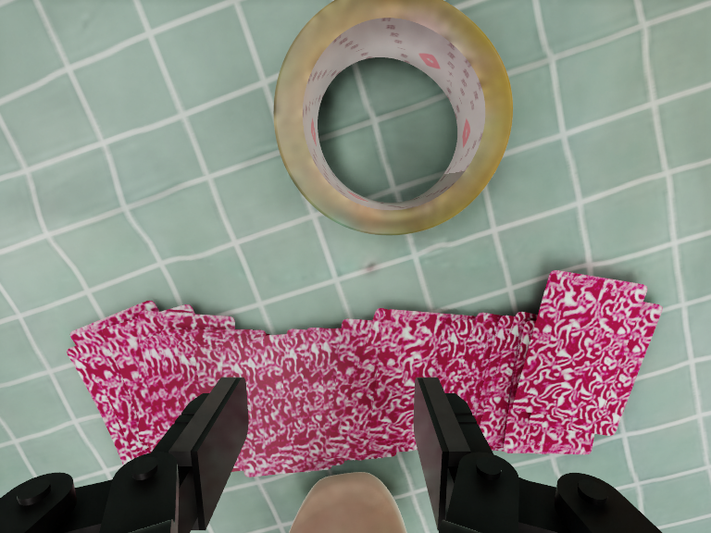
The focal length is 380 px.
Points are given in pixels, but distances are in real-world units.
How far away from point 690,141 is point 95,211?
32.5 centimetres

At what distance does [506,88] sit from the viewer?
0.155 m

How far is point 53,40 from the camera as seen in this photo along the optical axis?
200mm

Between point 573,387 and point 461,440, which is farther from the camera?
point 573,387

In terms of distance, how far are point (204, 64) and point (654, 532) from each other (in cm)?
24.2

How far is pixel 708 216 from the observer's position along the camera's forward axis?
21.3 cm

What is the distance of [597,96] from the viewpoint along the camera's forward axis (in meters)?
0.201

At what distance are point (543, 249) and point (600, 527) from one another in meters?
0.175

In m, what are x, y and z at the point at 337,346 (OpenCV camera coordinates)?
(-0.011, 0.048, 0.230)

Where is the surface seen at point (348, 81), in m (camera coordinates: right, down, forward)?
(-0.004, -0.098, 0.202)

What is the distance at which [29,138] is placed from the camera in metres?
0.212

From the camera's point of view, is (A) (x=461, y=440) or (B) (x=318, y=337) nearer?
(A) (x=461, y=440)

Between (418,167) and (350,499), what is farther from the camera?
(350,499)

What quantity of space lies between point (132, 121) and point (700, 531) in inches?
17.44

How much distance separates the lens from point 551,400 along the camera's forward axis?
22.6 cm

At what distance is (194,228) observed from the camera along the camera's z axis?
0.714 feet

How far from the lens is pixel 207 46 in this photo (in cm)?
19.9

